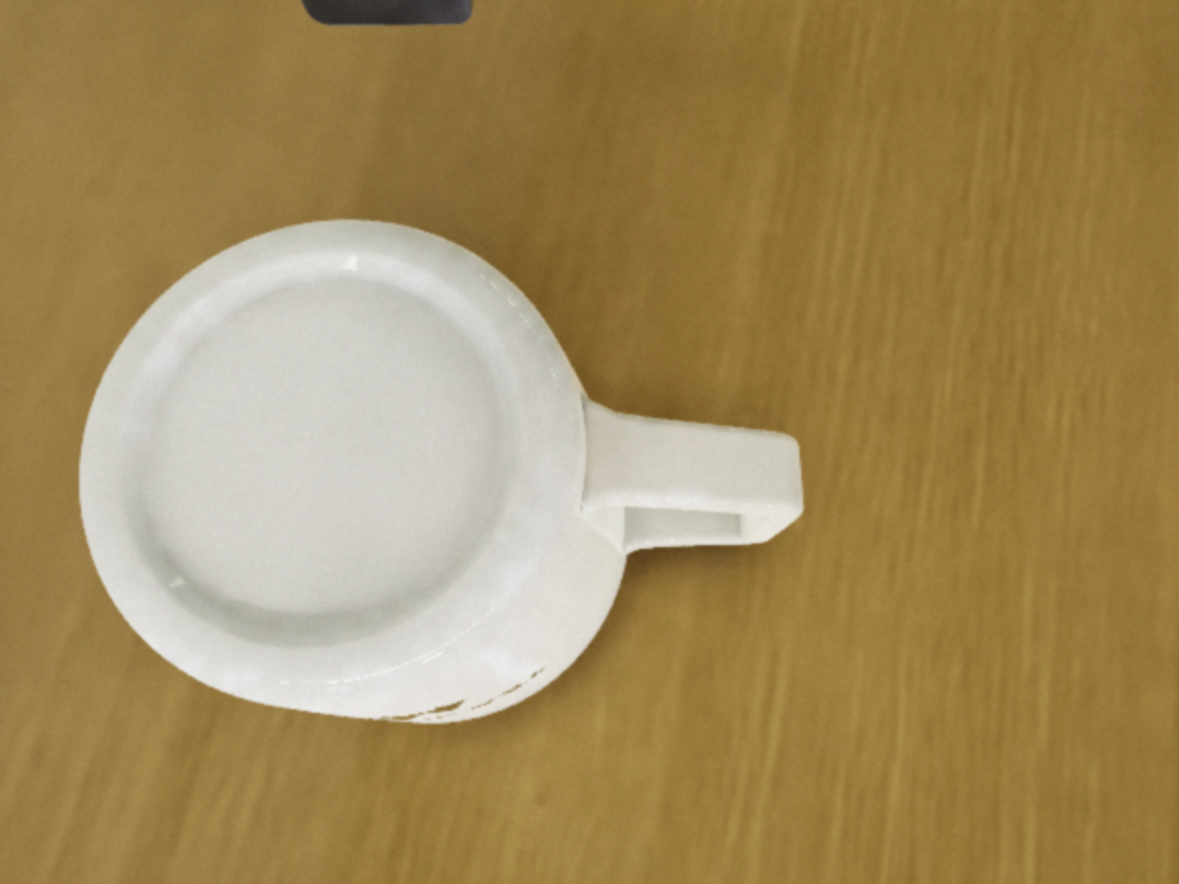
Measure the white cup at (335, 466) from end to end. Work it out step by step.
Real size ≈ 10.1 cm
Edges: (121, 343), (603, 621)
Apparent size = √((603 - 121)² + (621 - 343)²) = 556 px
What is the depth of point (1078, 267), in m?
0.214
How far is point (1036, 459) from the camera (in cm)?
20.1
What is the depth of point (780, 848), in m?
0.179
